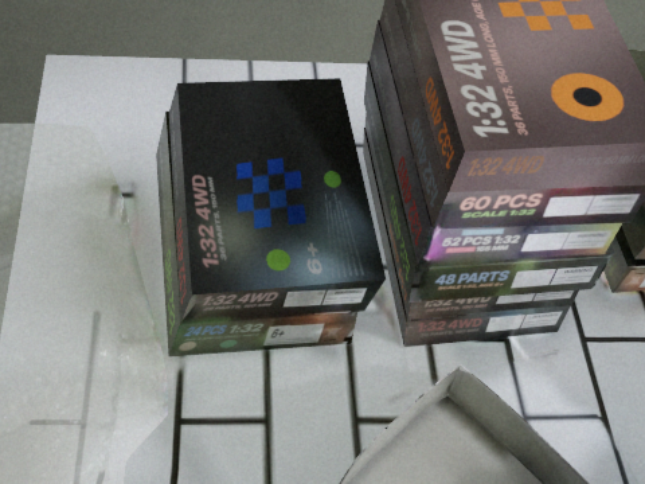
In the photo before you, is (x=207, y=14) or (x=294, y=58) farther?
(x=294, y=58)

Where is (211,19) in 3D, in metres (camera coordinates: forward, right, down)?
(1.176, -0.155, -0.310)

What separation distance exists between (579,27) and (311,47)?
0.727 metres

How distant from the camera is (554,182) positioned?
21.25 inches

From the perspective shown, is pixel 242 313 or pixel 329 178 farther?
pixel 329 178

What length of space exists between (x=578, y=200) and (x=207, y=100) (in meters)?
0.311

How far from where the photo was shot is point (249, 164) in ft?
2.175

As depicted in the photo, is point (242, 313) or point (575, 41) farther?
point (242, 313)

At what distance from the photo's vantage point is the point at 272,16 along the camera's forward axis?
1200 millimetres

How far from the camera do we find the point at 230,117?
0.690m

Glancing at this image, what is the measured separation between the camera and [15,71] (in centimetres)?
116.3

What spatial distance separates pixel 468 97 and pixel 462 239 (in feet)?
0.335

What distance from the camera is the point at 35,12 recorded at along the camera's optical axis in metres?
1.095

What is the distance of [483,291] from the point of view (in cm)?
63.2

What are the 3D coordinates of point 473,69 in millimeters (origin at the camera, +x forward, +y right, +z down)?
(547, 98, -112)

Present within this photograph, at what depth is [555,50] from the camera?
1.851ft

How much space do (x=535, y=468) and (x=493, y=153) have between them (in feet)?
0.785
